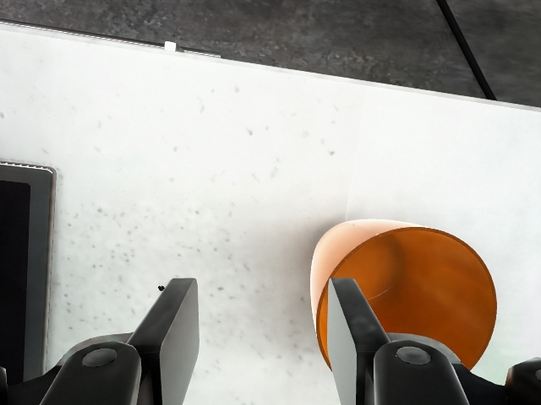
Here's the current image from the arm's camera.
> In a straight line, how far is the point at <492, 161> from the fingertips? Answer in a sentence.
The straight-line distance between the gripper tips and the point at <492, 161> is 200 mm.
> how far should the hand go to the side and up or down to be in front of the point at <516, 350>
Answer in a sentence.
To line the gripper up with the point at <516, 350>, it should move 164 mm right and 93 mm down.
> Along the approach direction, how far must the gripper still advance to reach the point at <516, 350>? Answer in a sentence.
Looking down the gripper's axis, the fingertips are behind the point at <516, 350> by 147 mm.
> How much does the wrist need to advance for the fingertips to be even with the point at <211, 149>? Answer in a sentence.
Ignoring sideways offset, the point at <211, 149> is ahead of the fingertips along the gripper's pointing direction by 127 mm.
> Which vertical way does the arm shift, in its camera's picture, to aim straight at the point at <211, 149>? Answer in a sentence.
In this camera frame, the fingers aim at the point at <211, 149> once they move up.
> How far is the point at <211, 149> displaced sideways from the gripper fingers? Answer in a sentence.
Seen from the wrist camera, the point at <211, 149> is offset from the fingertips by 30 mm left.
